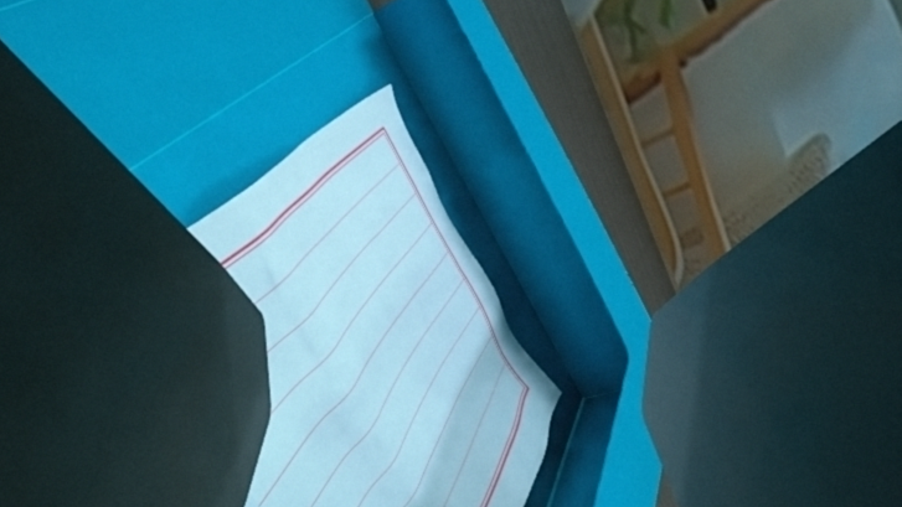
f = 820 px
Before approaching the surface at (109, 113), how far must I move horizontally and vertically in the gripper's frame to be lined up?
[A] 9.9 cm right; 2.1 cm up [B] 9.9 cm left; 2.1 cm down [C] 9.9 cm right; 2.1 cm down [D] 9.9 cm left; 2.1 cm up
[B] 9.9 cm left; 2.1 cm down
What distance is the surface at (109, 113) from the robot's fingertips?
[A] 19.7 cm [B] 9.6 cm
[A] 19.7 cm
